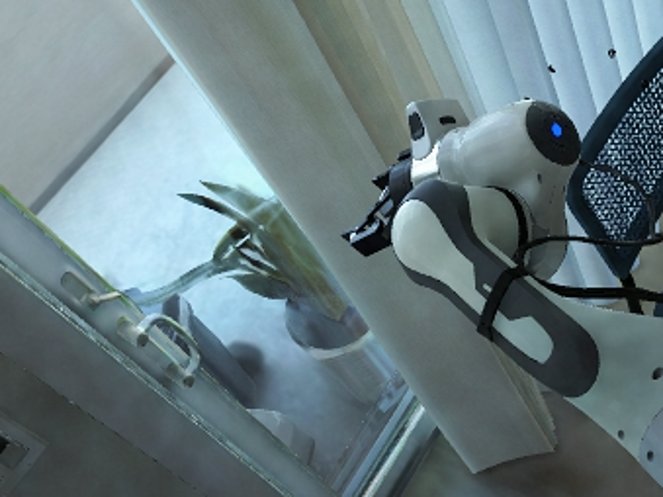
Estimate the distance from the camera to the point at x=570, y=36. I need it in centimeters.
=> Approximately 163 centimeters.
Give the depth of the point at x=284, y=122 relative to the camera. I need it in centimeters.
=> Approximately 114 centimeters.
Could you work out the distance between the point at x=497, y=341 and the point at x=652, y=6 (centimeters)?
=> Approximately 147 centimeters.
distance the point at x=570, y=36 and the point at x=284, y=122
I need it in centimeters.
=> Approximately 76 centimeters.
